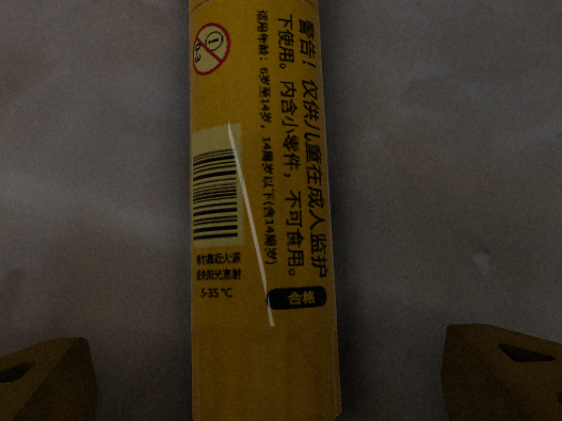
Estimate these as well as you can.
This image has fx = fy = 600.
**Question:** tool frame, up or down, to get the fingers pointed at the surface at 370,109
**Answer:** up

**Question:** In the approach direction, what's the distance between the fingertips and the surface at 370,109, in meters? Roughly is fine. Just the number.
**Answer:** 0.05

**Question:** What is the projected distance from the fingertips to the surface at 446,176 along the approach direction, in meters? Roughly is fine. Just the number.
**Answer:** 0.04

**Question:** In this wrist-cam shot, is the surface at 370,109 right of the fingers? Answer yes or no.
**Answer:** yes

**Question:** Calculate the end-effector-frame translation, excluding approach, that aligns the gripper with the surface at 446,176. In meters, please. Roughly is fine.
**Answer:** 0.04 right, 0.01 up

